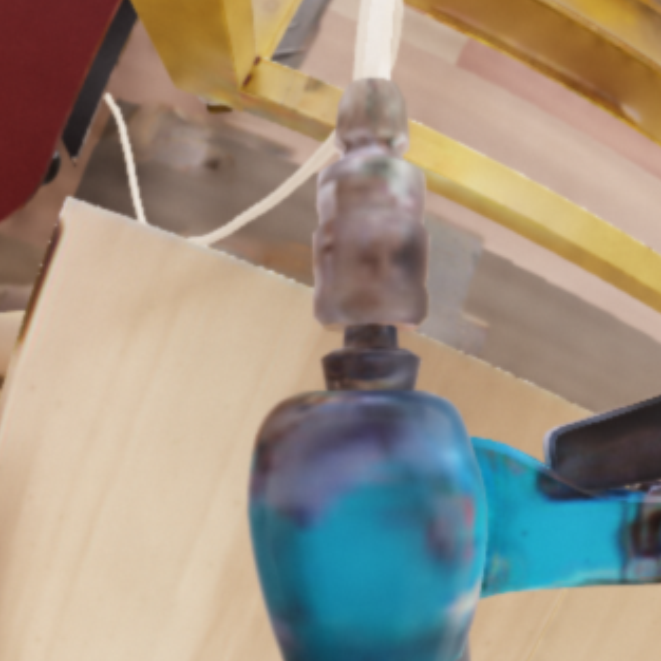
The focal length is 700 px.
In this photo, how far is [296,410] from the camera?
117 mm

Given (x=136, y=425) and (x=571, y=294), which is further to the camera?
(x=571, y=294)

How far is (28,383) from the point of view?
0.706 feet

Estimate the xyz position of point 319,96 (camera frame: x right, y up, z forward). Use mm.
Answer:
(-13, 220, 635)

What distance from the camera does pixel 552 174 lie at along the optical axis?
0.854 m

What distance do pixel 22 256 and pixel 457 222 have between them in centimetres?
53.2

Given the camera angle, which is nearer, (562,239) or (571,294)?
(562,239)

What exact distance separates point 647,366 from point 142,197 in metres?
0.680

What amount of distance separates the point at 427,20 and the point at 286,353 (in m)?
0.746

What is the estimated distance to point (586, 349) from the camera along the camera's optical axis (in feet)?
2.851

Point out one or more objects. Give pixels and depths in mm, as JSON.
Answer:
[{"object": "cream air hose", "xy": [379, 26], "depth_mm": 143}]

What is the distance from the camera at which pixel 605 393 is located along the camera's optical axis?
2.867ft

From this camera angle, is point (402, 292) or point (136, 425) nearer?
point (402, 292)

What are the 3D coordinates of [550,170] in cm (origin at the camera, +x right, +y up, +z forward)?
(27.1, 21.3, 85.3)

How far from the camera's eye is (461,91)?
2.758ft

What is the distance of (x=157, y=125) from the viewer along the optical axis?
2.687ft

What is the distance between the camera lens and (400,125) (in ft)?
0.434

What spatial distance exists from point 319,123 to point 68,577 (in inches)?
20.08
